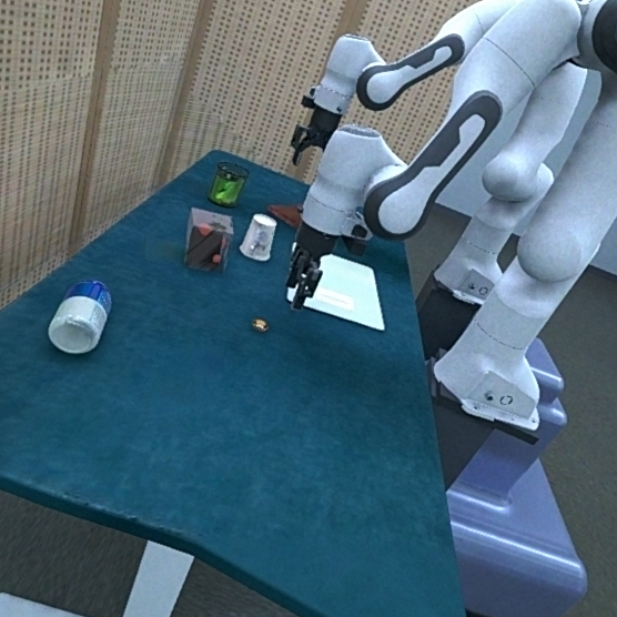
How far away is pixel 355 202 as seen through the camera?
85.9 cm

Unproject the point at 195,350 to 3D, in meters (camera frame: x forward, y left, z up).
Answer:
(0.836, 0.186, -0.069)

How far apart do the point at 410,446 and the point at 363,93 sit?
798 millimetres

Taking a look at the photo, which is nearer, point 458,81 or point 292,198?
point 458,81

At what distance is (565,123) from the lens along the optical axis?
119.3cm

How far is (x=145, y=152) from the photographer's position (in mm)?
1831

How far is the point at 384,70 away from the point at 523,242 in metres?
0.581

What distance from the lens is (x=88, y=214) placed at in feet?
5.410

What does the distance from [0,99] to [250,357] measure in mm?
819

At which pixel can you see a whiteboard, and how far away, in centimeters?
(354,282), 124.5 centimeters

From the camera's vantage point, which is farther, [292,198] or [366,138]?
[292,198]

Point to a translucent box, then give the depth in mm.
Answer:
(201, 254), 1028 mm

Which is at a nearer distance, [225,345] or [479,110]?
[479,110]

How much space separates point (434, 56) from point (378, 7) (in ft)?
2.342

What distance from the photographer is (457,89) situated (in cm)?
73.9

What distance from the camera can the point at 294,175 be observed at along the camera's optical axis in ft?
6.501

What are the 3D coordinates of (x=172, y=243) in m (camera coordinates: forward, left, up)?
(1.097, 0.296, 0.142)

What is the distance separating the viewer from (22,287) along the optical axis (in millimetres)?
1483

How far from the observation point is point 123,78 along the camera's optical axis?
1.491 metres

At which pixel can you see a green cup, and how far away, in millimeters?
(225,192), 1326 millimeters
